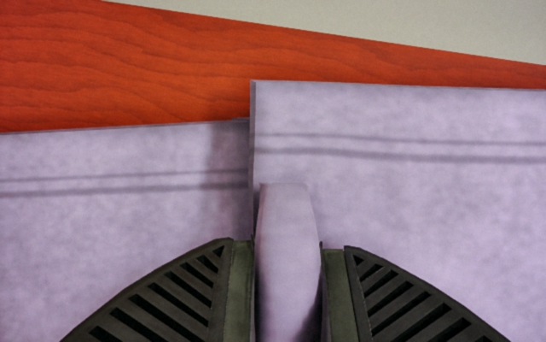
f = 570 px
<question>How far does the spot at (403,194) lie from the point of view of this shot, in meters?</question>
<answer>0.137m.</answer>
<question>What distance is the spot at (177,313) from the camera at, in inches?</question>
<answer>3.9in.</answer>
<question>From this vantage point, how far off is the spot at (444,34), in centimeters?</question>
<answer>26.5cm.</answer>
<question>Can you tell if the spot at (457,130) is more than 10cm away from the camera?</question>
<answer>Yes.</answer>
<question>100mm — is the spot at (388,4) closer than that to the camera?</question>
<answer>No.</answer>
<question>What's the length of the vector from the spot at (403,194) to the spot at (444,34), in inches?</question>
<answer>6.0in.</answer>
